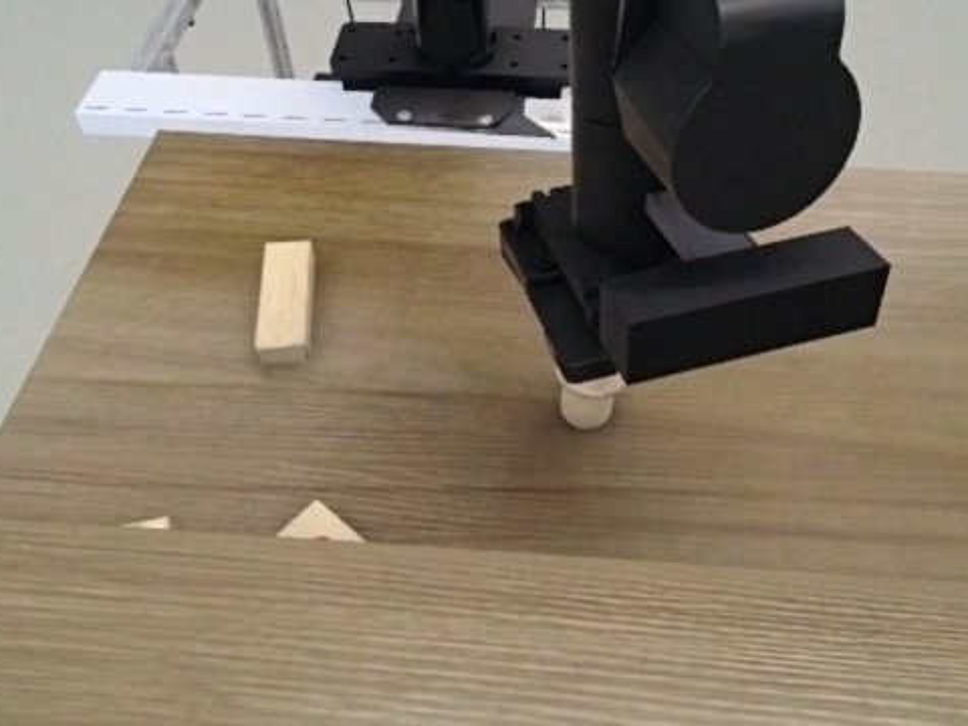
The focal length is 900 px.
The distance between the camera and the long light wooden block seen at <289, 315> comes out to 55.1 cm.
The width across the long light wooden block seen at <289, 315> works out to 3.4 cm.
